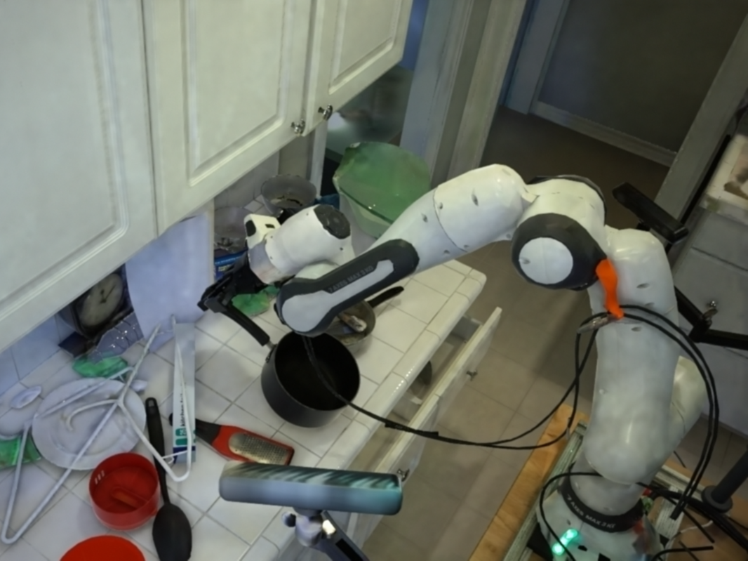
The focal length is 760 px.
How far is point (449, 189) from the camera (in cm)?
108.7
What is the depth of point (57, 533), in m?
1.306
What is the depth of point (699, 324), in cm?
143.8
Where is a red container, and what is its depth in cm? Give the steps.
Position in the image: (125, 480)
Opposite edges: (119, 453), (130, 529)
Size in the image = √((130 − 119)² + (529 − 453)²) = 77 px
Actual size ≈ 13.3 cm
Distance = focal length × actual size ÷ size in the image = 760 × 13.3 ÷ 77 = 131.3 cm
